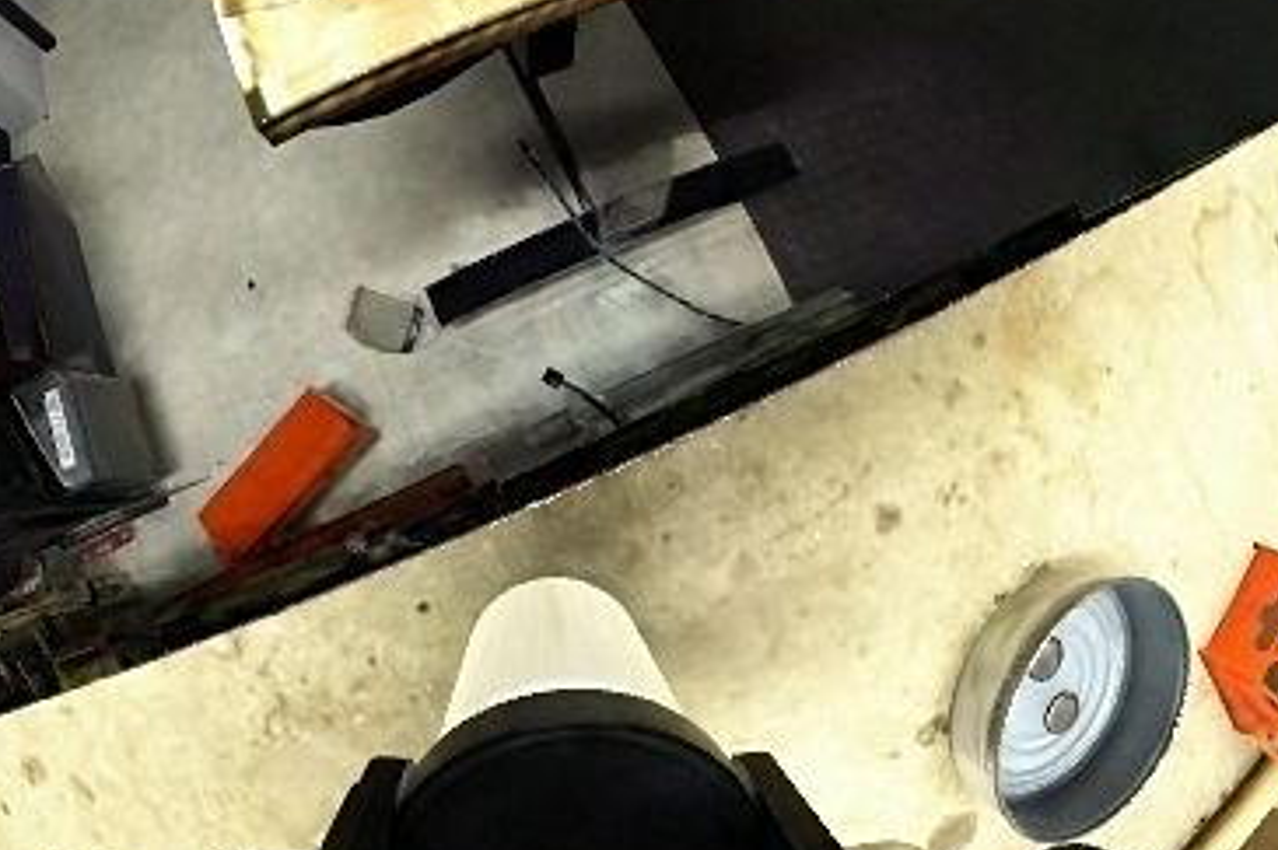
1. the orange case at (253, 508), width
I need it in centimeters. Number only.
12.0
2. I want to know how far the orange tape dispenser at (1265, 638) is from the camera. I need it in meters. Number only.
0.166
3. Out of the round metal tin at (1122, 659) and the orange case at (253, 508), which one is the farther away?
orange case
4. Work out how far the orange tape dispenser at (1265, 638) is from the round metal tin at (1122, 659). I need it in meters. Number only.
0.099
